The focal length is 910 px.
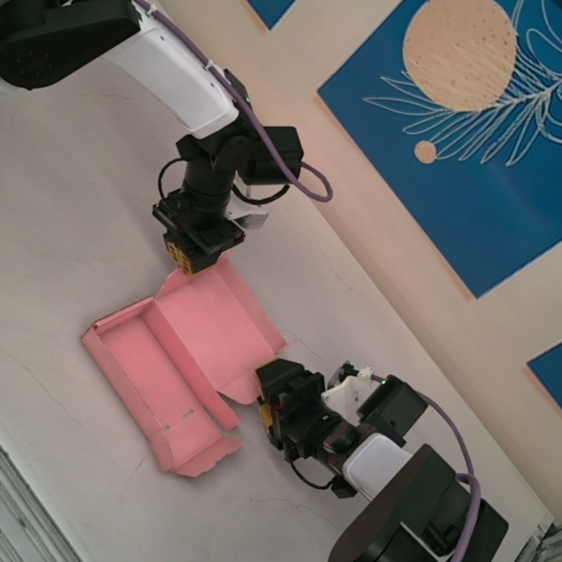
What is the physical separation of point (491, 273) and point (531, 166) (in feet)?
0.601

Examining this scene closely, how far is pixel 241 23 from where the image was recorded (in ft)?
4.916

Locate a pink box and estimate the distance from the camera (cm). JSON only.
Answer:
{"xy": [162, 373], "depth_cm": 114.6}

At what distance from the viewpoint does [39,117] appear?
1256mm

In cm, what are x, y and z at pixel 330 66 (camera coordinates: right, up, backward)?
(7.9, 34.0, -143.1)

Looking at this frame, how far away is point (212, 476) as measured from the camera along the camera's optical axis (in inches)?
43.81

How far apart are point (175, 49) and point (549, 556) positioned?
106.2 cm

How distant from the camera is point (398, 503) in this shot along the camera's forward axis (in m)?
0.676

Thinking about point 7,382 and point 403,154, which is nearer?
point 7,382

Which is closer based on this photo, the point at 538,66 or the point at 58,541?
the point at 58,541

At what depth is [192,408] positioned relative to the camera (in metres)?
1.147

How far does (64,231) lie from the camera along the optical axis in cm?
117.7

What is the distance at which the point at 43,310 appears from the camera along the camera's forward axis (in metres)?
1.093

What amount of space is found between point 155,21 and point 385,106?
0.650 metres

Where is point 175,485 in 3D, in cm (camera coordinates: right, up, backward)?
(-12.5, -24.3, -107.4)

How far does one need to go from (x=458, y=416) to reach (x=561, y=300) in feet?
0.838

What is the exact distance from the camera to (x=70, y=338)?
43.13 inches

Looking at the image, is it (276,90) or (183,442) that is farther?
(276,90)
